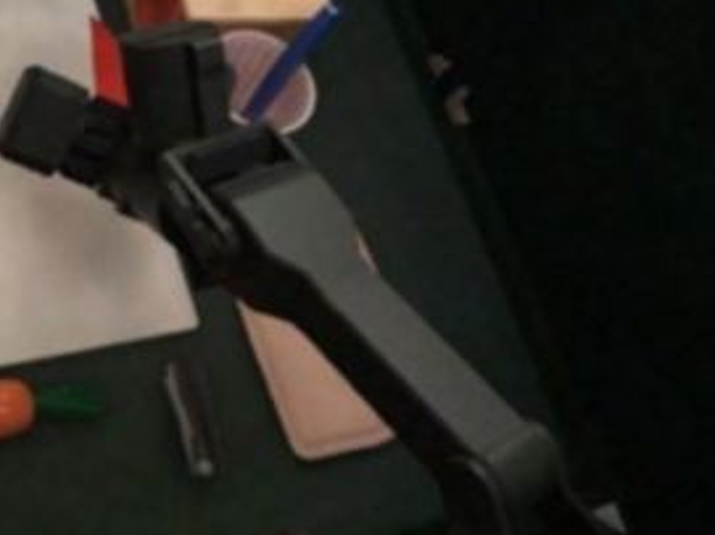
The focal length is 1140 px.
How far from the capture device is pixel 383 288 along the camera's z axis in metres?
0.586

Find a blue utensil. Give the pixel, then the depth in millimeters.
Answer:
[310,40], 960 millimeters

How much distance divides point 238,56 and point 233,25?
31 mm

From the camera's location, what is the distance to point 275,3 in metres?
1.005

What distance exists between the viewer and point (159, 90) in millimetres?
614

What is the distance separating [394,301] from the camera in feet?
1.909

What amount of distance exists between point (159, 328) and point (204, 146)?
350 mm

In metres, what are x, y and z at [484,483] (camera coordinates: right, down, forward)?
(0.056, 0.097, 0.519)

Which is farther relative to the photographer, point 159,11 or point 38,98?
point 159,11

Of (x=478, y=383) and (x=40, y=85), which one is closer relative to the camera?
(x=478, y=383)

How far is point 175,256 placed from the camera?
0.974 m

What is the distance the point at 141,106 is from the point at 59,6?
0.453 metres

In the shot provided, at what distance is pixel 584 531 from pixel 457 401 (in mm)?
95

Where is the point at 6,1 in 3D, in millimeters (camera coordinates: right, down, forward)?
(-313, -238, 998)

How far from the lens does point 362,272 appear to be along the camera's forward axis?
59.0 cm

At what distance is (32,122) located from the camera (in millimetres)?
693

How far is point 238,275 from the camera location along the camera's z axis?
601 mm

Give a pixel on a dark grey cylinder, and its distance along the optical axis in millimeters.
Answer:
(201, 465), 882 millimeters

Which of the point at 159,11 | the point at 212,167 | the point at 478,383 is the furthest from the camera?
the point at 159,11
